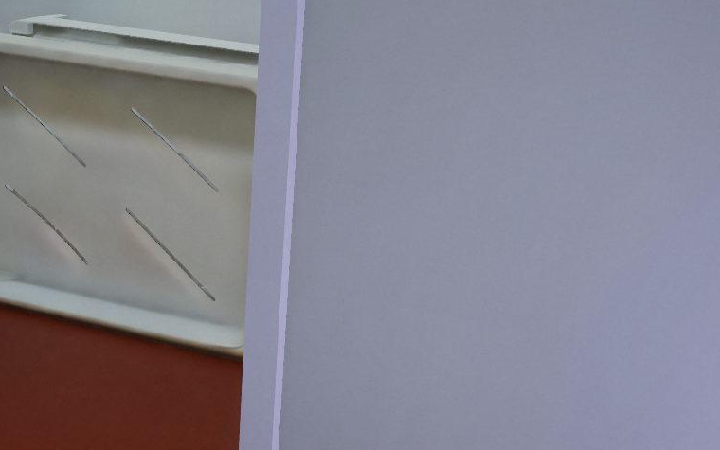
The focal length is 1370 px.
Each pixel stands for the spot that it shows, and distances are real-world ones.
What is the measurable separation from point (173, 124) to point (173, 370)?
25.2cm

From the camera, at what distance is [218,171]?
54.63 inches

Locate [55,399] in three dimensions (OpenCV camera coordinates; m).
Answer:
(-0.283, 0.162, 1.259)

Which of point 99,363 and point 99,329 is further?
point 99,329

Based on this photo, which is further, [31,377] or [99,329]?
[99,329]

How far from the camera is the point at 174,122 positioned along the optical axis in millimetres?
1395

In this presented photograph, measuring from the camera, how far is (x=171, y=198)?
141.8 cm

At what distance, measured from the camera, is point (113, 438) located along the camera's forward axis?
1.19 meters

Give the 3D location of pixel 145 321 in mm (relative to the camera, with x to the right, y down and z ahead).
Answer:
(-226, 101, 1431)

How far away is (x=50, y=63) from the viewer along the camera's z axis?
1434 millimetres

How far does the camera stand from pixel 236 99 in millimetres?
1360

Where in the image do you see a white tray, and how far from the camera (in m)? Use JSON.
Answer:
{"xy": [21, 146], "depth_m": 1.476}

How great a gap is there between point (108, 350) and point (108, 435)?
8.01 inches

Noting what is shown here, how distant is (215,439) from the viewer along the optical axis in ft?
3.95

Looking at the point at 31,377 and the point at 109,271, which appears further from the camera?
the point at 109,271

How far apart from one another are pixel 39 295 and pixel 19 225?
82 mm

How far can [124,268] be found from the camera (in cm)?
145.9

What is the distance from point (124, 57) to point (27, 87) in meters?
0.15
